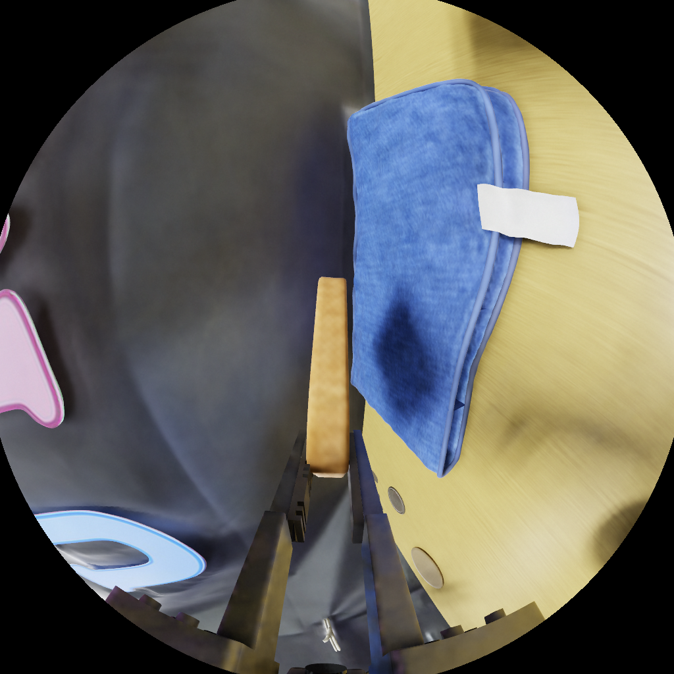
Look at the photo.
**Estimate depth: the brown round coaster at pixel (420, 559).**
28 cm

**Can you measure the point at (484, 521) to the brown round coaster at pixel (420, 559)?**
24 cm

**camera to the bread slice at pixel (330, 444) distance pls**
8 cm

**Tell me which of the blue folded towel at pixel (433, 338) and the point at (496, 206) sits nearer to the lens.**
The point at (496, 206)

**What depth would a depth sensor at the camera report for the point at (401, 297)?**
21 cm

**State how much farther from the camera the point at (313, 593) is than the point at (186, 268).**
25 cm

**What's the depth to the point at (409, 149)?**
14 cm

